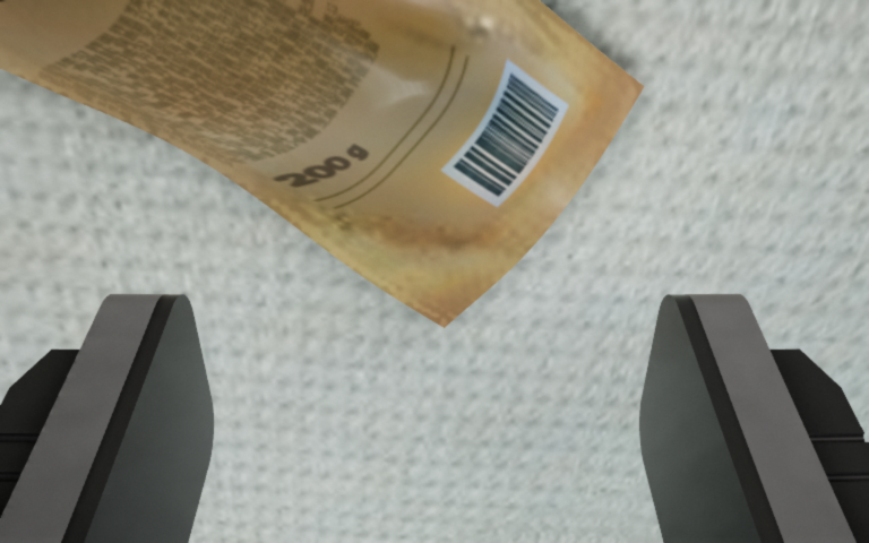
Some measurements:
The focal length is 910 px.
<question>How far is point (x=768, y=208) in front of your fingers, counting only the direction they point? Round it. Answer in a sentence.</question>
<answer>Measured along the approach axis, the fingertips are short of point (x=768, y=208) by 15 cm.</answer>
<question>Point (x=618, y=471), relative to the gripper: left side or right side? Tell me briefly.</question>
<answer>To center on point (x=618, y=471), the arm must translate right.</answer>
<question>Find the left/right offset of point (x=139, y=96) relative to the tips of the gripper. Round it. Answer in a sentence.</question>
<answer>The sideways correction needed to align the end effector with point (x=139, y=96) is 7 cm left.</answer>
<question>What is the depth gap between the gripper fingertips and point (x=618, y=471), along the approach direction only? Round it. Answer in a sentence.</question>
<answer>Along where the gripper points, the separation between its tips and point (x=618, y=471) is 15 cm.</answer>
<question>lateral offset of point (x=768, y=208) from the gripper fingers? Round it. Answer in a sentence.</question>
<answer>The left-right offset of point (x=768, y=208) with respect to the end effector is 10 cm right.</answer>
